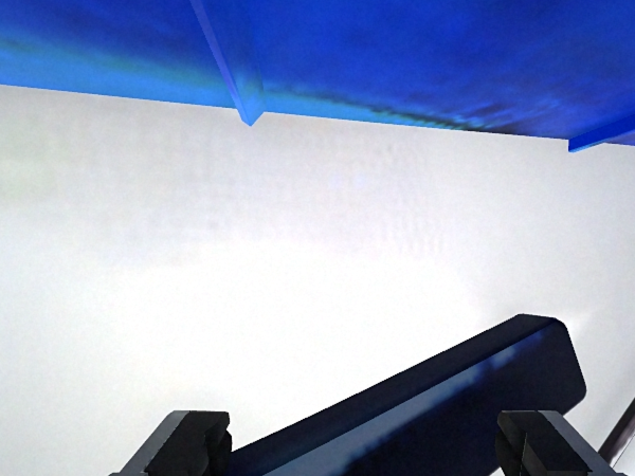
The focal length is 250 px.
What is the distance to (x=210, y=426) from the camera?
0.223ft

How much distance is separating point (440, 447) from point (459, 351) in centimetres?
3.2

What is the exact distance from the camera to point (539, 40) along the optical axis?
5.4cm

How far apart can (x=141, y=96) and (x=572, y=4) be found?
0.376 feet

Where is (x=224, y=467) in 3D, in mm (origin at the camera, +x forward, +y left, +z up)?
(73, 23, -63)

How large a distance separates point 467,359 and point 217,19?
115mm

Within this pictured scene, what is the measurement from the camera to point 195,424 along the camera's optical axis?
0.227ft

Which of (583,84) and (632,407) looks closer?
(583,84)

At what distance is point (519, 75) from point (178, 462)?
13.6 cm

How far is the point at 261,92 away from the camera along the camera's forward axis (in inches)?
3.15

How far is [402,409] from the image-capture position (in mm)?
73

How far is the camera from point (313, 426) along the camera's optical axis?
0.080 metres

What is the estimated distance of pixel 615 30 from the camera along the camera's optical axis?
4.9 cm

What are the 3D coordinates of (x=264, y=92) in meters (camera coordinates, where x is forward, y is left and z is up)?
(0.081, 0.014, 0.045)

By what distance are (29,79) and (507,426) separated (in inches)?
6.25

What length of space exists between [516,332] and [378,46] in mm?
108

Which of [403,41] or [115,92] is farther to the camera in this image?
[115,92]

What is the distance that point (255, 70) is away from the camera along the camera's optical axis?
7.0cm

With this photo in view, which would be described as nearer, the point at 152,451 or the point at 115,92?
the point at 152,451

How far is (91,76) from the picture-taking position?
7.8 centimetres

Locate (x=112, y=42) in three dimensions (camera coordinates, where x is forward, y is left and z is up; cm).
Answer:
(6.5, 4.4, 4.4)
